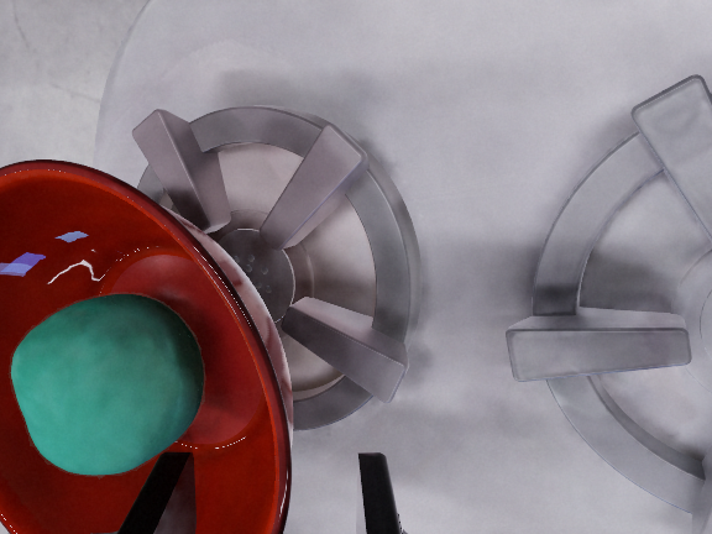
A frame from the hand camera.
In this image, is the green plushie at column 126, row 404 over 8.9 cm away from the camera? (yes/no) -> Yes.
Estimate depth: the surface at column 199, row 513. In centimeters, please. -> 22.1 cm.
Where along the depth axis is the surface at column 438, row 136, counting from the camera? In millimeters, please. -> 199 mm.
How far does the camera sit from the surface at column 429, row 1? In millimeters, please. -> 191 mm.
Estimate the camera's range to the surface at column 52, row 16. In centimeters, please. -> 80.9 cm.
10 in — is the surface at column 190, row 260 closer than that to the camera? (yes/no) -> Yes.
